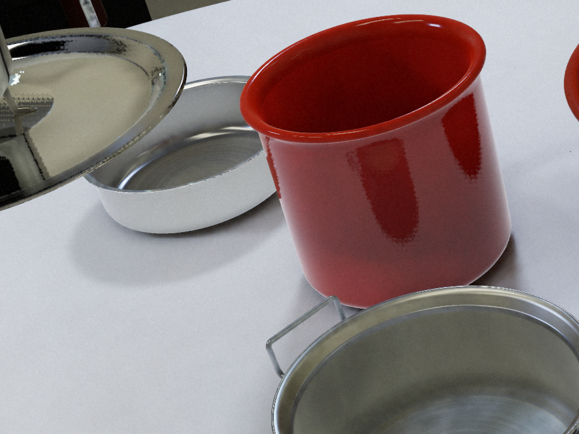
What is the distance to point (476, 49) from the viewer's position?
21.35 inches

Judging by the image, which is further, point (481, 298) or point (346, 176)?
point (346, 176)

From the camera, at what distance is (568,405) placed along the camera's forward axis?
1.591ft

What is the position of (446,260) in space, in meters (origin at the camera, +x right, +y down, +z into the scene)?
(0.057, 0.016, 0.546)

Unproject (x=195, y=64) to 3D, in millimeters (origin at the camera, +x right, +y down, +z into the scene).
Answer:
(-50, -80, 792)

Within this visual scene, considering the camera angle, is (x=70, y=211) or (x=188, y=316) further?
(x=70, y=211)

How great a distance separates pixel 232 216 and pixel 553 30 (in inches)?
7.50

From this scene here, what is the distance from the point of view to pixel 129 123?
34.1 cm

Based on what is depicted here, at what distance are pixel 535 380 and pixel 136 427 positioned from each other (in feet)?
0.474

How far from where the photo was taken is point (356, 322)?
1.624 feet

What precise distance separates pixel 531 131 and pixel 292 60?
0.401 feet

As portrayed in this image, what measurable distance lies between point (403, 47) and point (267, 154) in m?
0.075

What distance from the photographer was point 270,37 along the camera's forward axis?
0.798 m

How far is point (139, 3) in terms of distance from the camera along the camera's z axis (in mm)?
1481

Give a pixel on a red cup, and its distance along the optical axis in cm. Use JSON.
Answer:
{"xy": [360, 96], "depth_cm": 60.0}

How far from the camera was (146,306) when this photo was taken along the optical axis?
60.6 centimetres

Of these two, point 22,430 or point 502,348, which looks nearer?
point 502,348

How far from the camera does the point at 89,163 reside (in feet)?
1.054
